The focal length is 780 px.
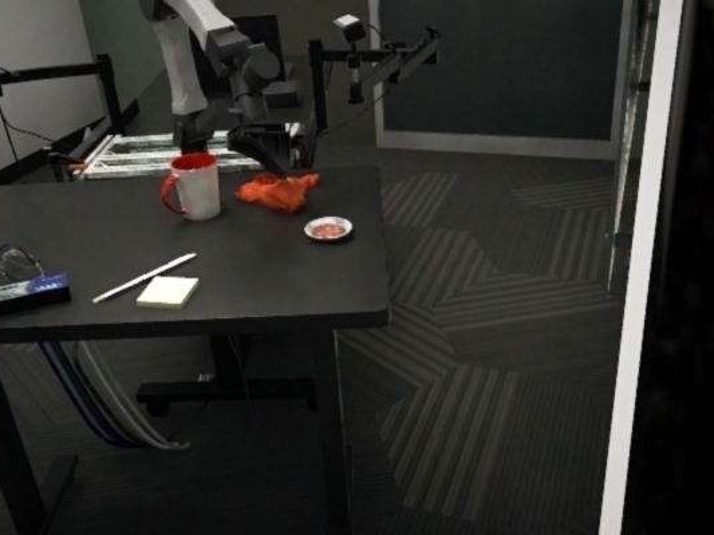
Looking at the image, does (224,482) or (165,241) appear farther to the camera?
(224,482)

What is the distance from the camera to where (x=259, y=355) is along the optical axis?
100.45 inches

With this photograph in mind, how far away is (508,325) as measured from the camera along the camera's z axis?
2.614 m

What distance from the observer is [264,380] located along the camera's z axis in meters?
2.259

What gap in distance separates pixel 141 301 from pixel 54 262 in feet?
0.853

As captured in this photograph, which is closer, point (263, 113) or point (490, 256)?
point (263, 113)

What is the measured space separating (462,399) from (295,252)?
108.7cm

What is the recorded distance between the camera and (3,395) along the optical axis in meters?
1.674

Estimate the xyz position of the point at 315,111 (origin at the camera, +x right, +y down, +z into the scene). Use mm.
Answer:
(-108, -406, 2016)

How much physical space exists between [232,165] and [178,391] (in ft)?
2.630

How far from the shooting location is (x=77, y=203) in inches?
63.53

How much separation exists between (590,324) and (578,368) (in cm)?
25.9

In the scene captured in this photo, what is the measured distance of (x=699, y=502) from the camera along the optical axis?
0.873 metres

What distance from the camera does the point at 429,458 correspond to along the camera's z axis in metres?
2.075

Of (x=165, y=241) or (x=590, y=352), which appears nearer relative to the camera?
(x=165, y=241)

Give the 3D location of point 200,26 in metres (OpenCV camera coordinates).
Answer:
(-0.297, -0.457, 1.458)

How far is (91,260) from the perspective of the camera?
1387 mm
